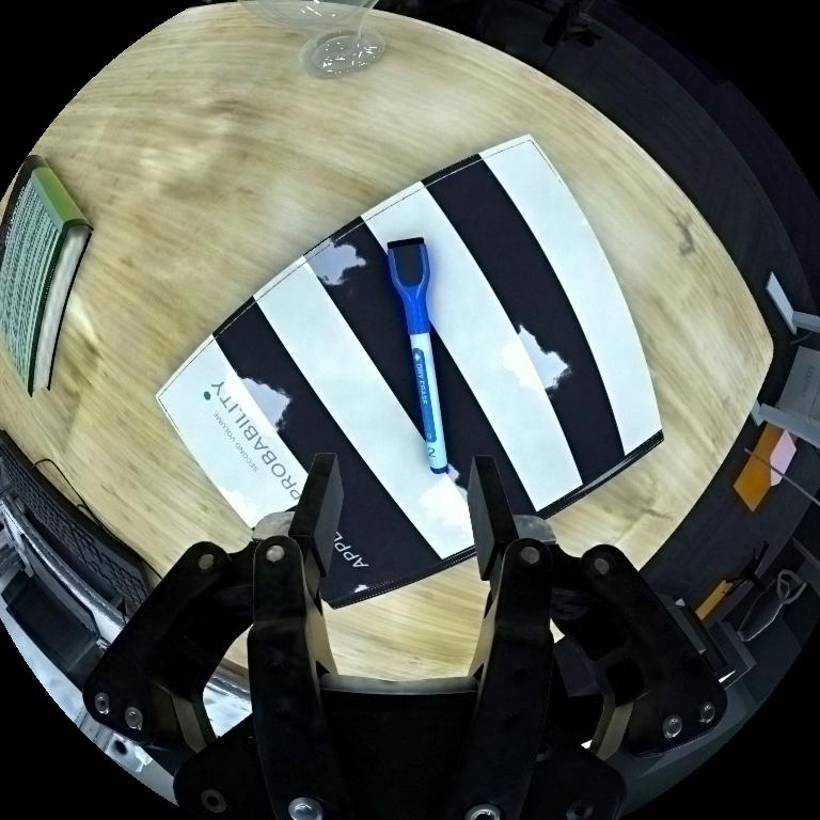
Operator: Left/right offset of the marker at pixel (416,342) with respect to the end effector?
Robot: right 0.5 cm
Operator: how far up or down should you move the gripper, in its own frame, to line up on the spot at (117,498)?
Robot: down 12.0 cm
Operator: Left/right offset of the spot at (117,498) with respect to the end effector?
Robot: left 31.0 cm
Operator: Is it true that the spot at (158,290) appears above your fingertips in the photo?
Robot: yes
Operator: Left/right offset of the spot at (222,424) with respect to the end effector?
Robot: left 11.4 cm
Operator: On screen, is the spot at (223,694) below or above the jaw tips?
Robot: below
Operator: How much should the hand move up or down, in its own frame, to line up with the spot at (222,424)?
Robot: down 1.9 cm
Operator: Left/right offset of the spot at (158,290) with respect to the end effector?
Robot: left 18.0 cm
